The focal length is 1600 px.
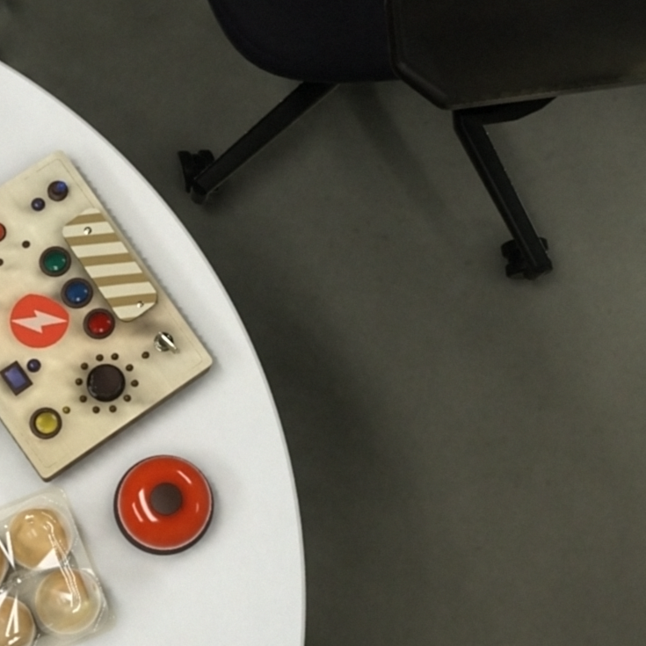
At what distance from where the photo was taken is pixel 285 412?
1911 mm

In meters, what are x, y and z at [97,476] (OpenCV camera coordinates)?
(-0.162, 0.110, 1.142)

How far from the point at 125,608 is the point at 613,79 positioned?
0.58 meters

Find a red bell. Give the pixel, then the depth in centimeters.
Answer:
[181, 510], 110.6 centimeters

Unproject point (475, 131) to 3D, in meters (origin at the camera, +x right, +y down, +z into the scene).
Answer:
(0.179, -0.226, 1.885)

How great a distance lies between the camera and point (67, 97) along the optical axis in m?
1.96

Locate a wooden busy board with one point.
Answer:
(66,337)

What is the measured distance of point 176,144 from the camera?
196.7cm

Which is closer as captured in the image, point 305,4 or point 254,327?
point 305,4

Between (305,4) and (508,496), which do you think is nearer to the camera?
(305,4)

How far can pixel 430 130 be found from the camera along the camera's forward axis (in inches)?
79.36

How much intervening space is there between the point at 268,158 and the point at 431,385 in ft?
1.13

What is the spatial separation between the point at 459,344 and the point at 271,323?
23.3 cm

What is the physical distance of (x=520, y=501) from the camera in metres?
1.93

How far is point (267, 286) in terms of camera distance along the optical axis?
194.3 cm

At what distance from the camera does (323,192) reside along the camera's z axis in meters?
1.98

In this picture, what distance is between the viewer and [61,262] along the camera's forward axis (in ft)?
3.73

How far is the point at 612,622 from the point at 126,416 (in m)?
0.97

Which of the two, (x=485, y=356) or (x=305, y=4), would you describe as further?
(x=485, y=356)
